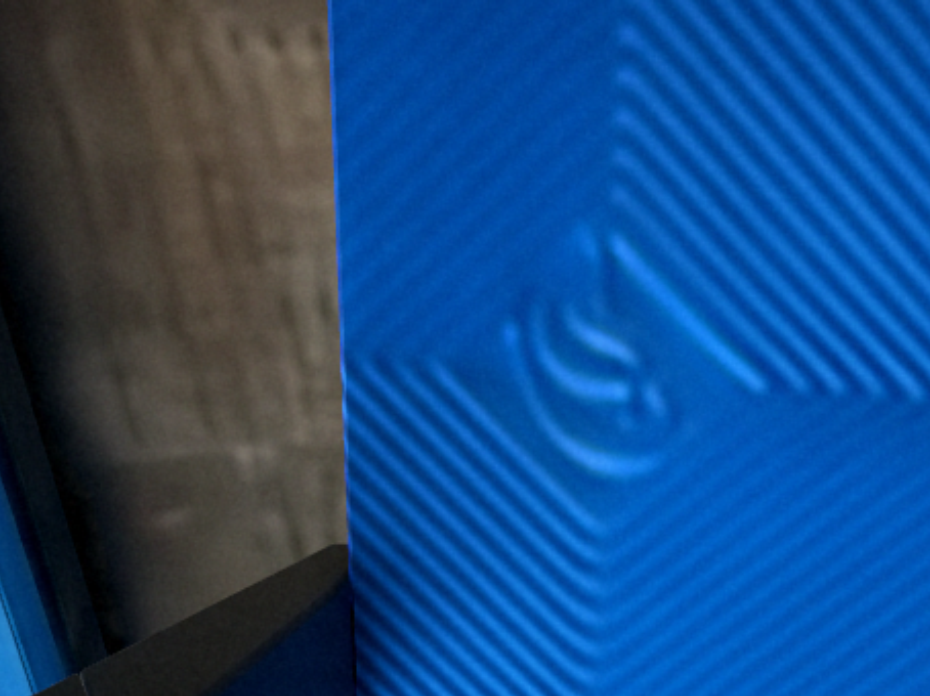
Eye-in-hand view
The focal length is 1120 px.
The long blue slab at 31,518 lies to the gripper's left.
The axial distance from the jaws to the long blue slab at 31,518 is 3.5 cm.
